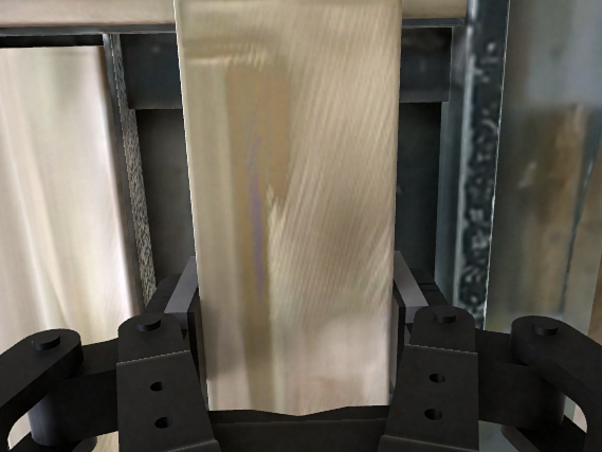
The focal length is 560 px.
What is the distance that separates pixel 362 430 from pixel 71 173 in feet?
0.37

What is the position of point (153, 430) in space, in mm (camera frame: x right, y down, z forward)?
(-20, 27, 75)

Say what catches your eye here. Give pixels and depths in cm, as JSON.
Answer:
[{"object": "wooden block", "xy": [253, 100], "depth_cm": 11.4}]

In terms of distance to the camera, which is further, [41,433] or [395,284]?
[395,284]

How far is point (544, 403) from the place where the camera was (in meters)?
0.11

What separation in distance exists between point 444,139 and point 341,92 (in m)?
0.07

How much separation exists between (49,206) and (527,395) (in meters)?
0.13

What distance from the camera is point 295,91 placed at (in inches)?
4.47

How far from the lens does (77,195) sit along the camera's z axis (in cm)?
16.0

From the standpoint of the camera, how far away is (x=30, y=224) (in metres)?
0.16

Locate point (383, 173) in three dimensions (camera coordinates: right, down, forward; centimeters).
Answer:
(1.8, -1.1, 11.9)

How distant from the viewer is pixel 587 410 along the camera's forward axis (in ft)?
0.30

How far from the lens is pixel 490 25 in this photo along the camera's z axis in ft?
0.49

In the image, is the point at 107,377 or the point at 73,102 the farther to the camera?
the point at 73,102

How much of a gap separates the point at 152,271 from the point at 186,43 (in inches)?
3.74

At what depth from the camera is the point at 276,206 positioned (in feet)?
0.40

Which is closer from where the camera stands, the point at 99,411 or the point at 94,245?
the point at 99,411

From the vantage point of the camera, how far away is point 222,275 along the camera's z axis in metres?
0.13
